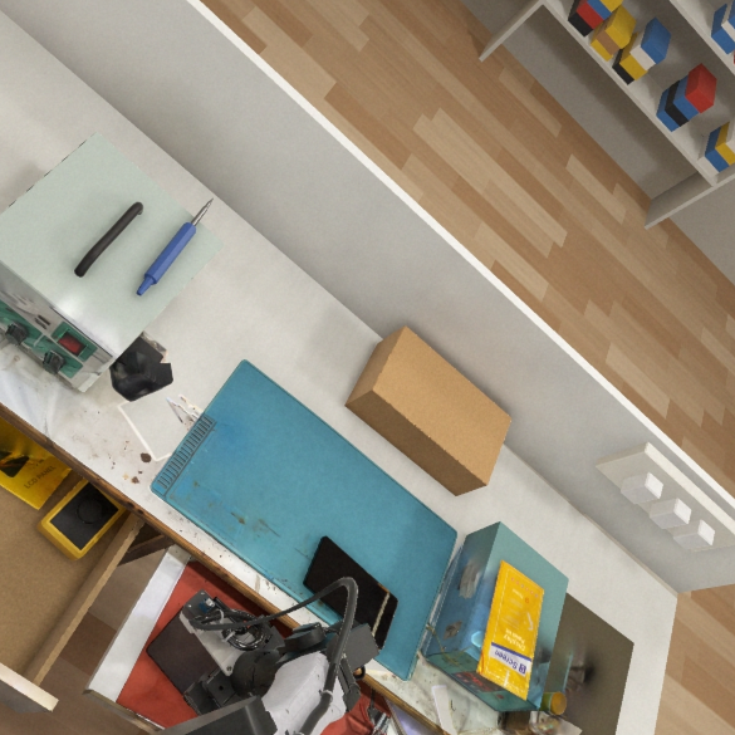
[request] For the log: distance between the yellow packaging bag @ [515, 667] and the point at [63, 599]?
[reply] Estimated: 24.3 inches.
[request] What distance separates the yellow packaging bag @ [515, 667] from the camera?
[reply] The depth is 44.7 inches.
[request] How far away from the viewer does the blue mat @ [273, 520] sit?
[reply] 43.4 inches, roughly.
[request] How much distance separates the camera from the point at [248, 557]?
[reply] 41.8 inches from the camera.
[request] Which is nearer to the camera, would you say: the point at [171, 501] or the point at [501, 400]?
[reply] The closer one is the point at [171, 501].
